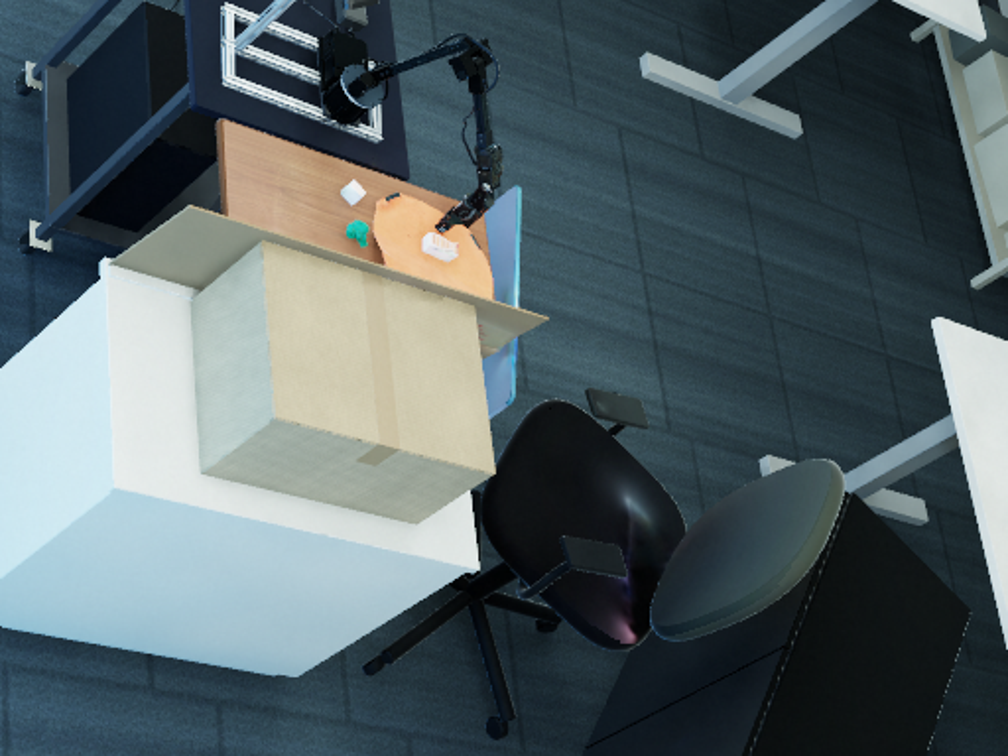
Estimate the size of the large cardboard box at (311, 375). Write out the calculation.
Actual span ≈ 56.9 cm
Opposite edges: (193, 348), (487, 417)
Apparent span = √((487 - 193)² + (417 - 348)²) = 302 px
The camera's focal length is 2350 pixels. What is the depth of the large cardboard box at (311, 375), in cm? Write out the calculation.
Distance from the camera = focal length · actual span / apparent span = 2350 · 56.9 / 302 = 442.8 cm
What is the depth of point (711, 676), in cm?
526.3
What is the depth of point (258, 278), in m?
4.278
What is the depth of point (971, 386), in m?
5.986
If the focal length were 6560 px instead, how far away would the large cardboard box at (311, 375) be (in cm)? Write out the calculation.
Distance from the camera = focal length · actual span / apparent span = 6560 · 56.9 / 302 = 1236.0 cm
